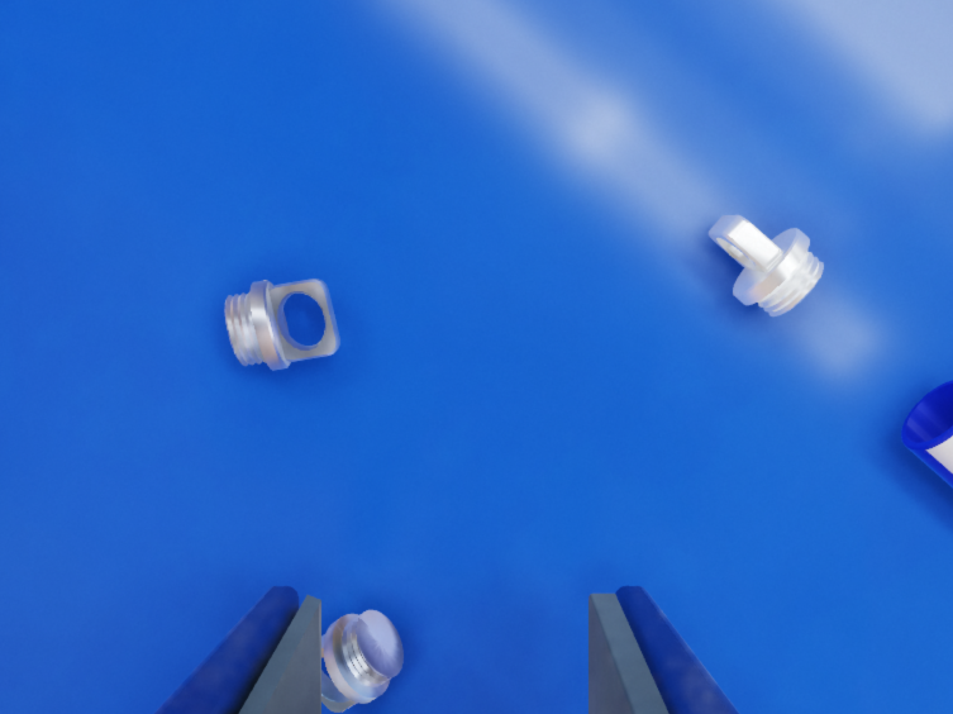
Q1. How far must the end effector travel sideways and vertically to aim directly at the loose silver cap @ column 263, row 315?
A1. Left by 2.6cm, then up by 4.3cm.

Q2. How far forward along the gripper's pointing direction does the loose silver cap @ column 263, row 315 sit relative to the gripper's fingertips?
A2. Approximately 1.7cm.

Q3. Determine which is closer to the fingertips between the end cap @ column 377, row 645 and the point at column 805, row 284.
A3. The end cap @ column 377, row 645.

